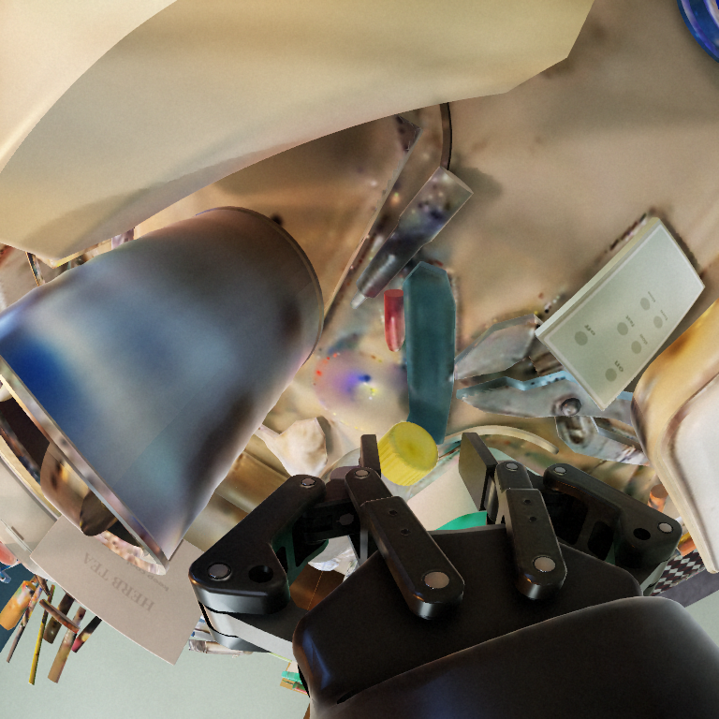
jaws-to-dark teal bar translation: right by 10 millimetres, up by 36 millimetres, forward by 13 millimetres
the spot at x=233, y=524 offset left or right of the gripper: left by 116 millimetres
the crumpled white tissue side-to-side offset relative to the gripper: left by 69 millimetres
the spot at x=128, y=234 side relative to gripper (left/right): left
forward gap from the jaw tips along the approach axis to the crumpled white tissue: 57 millimetres
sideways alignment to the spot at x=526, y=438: right by 68 millimetres
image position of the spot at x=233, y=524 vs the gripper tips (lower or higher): lower
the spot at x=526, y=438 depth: 185 millimetres
